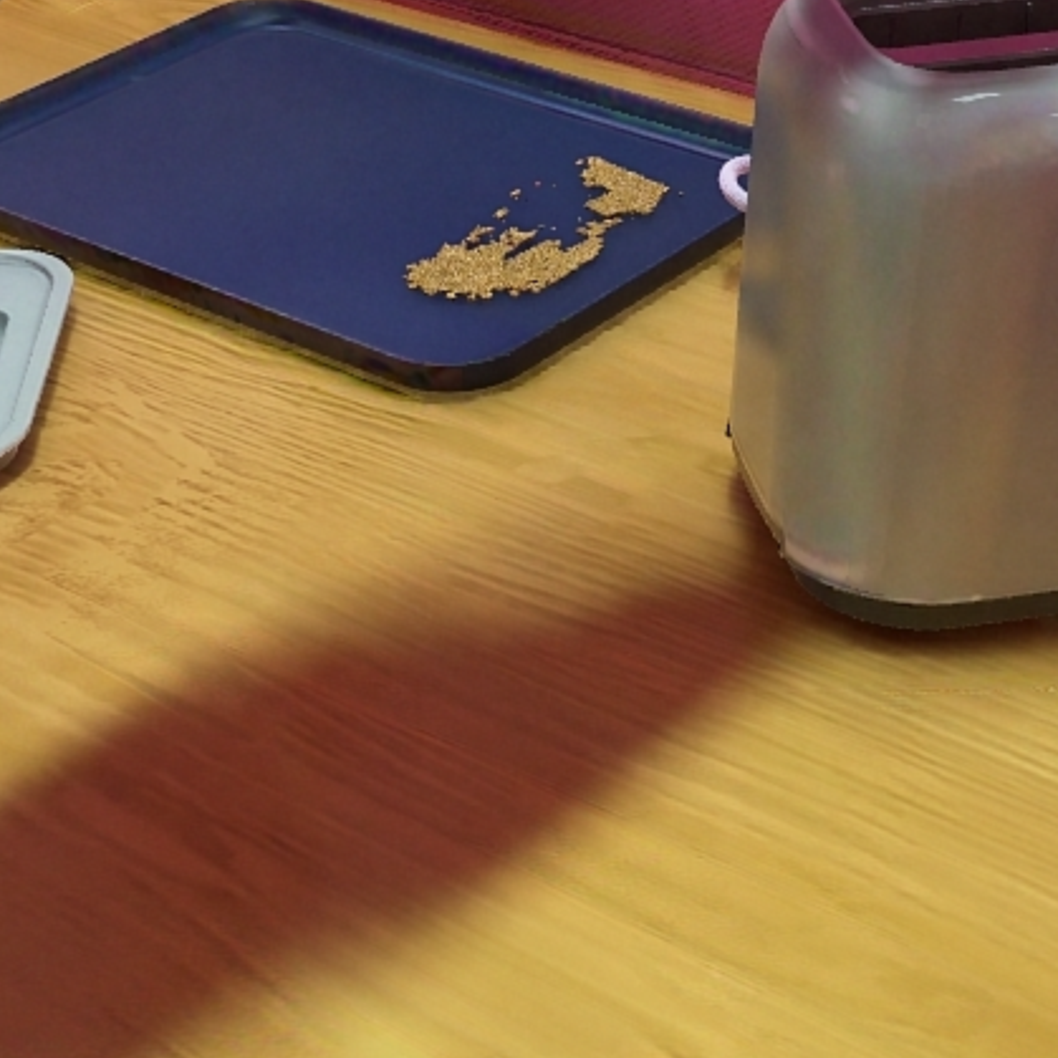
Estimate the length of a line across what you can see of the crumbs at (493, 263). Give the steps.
Actual size ≈ 5.9 cm
Edges: (419, 263), (583, 263)
Apparent size = 583 − 419 = 164 px
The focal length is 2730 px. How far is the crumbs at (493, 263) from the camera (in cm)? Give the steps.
Distance from the camera = focal length × actual size ÷ apparent size = 2730 × 5.9 ÷ 164 = 98.2 cm
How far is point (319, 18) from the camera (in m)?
1.177
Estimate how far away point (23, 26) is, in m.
1.203
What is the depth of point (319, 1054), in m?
0.650
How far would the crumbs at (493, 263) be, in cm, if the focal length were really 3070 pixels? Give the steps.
Distance from the camera = focal length × actual size ÷ apparent size = 3070 × 5.9 ÷ 164 = 110.4 cm
